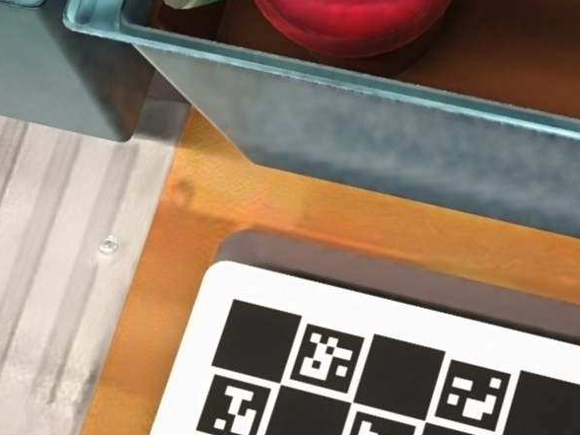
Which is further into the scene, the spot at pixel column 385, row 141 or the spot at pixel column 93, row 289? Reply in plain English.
The more distant is the spot at pixel column 93, row 289.
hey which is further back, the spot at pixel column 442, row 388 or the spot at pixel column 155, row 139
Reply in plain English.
That would be the spot at pixel column 155, row 139.
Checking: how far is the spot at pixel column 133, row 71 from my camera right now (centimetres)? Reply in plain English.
I'd estimate 52.7 cm.
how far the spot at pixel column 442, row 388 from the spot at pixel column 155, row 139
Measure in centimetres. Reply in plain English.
I get 13.4 cm.
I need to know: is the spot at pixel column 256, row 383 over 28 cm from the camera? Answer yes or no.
Yes.
